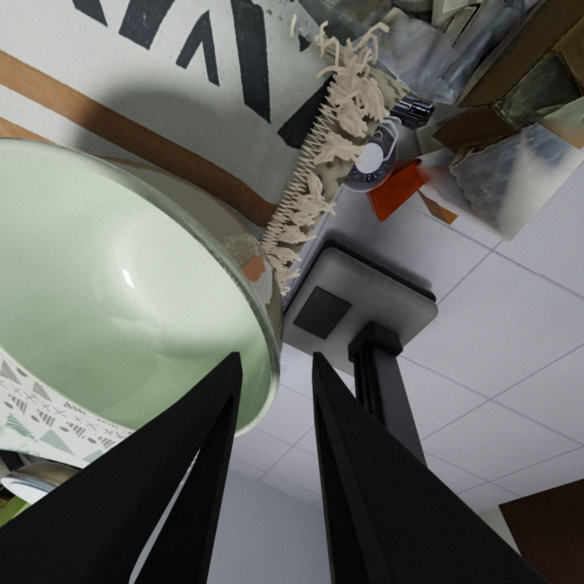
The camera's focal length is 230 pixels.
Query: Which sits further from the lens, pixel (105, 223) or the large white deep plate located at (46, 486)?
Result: The large white deep plate located at (46, 486).
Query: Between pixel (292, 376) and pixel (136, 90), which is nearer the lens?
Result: Pixel (136, 90).
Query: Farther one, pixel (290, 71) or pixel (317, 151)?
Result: Pixel (317, 151).
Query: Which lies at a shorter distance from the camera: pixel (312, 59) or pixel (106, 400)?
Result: Pixel (312, 59).
